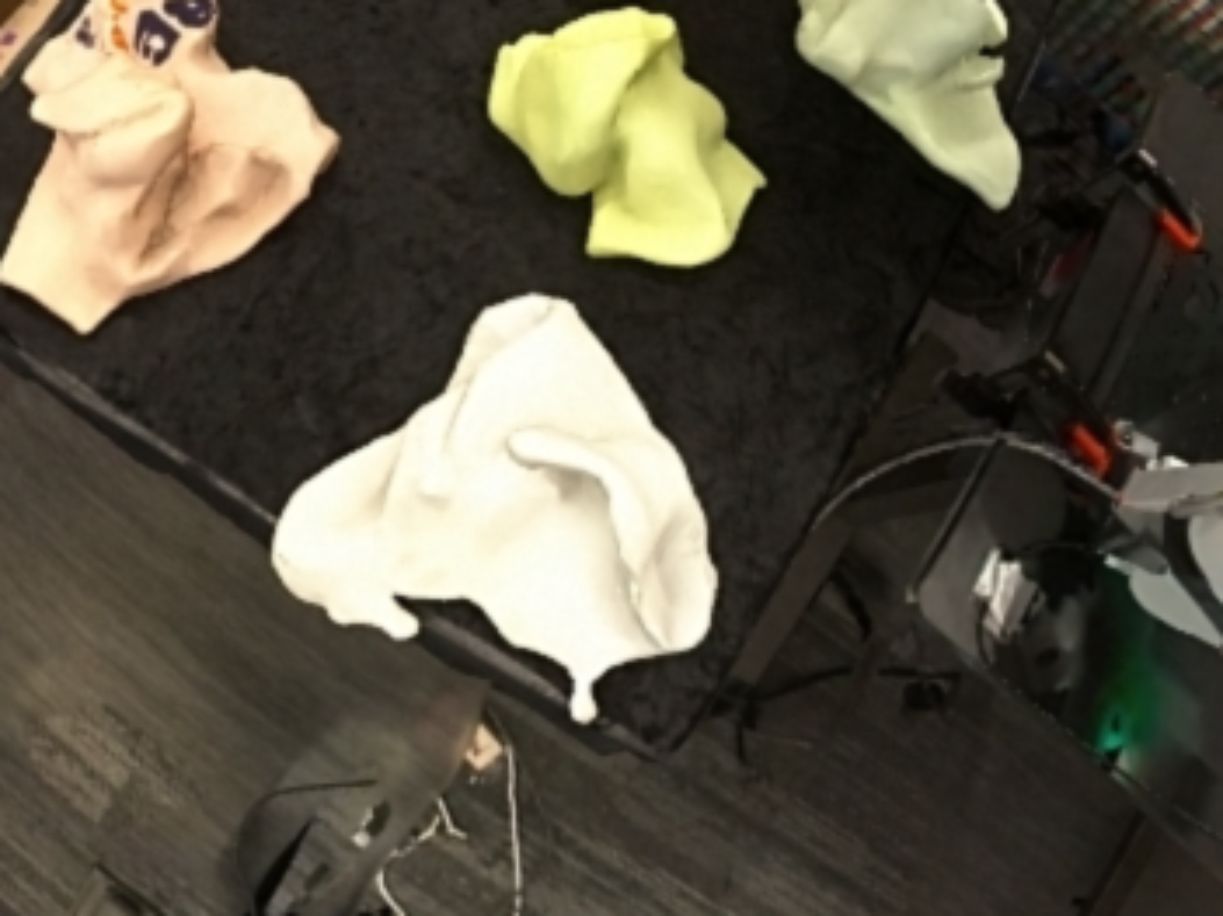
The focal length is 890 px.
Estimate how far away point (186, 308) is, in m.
0.47
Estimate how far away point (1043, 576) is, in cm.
55.4
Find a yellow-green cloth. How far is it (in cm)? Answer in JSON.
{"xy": [604, 137], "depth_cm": 42.6}
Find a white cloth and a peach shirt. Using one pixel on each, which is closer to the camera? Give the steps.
White cloth: at (608, 579), depth ≈ 43.7 cm
Peach shirt: at (134, 130), depth ≈ 37.0 cm
Depths: 37.0 < 43.7
Answer: peach shirt
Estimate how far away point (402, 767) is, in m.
1.31
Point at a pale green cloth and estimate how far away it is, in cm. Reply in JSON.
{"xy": [932, 67], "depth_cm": 48.7}
